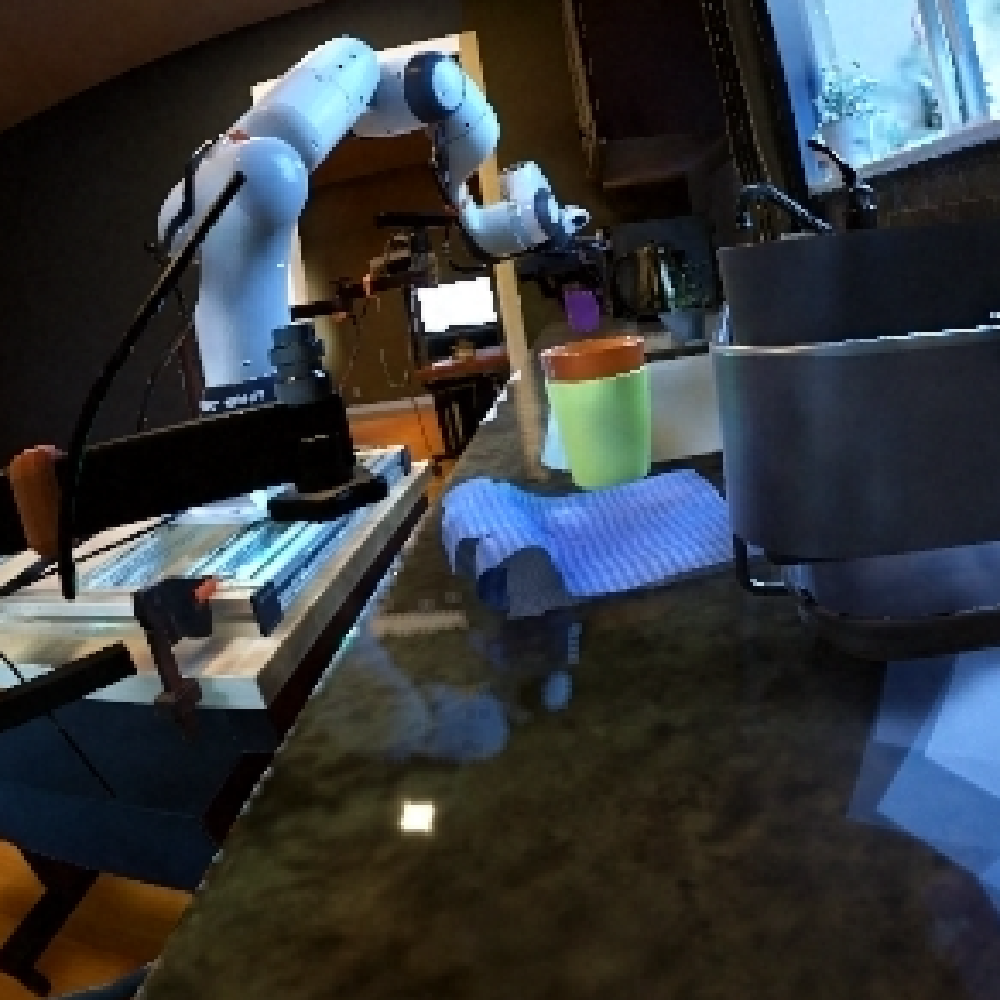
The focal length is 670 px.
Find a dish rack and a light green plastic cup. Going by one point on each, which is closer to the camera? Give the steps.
Dish rack: at (885, 477), depth ≈ 19.0 cm
Light green plastic cup: at (594, 426), depth ≈ 46.5 cm
Depths: 19.0 < 46.5
Closer: dish rack
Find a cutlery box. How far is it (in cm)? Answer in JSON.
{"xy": [977, 268], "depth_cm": 17.0}
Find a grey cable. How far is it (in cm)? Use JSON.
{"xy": [104, 994], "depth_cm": 11.3}
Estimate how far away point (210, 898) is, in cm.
14.5
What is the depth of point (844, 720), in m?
0.196
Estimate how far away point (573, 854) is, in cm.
16.2
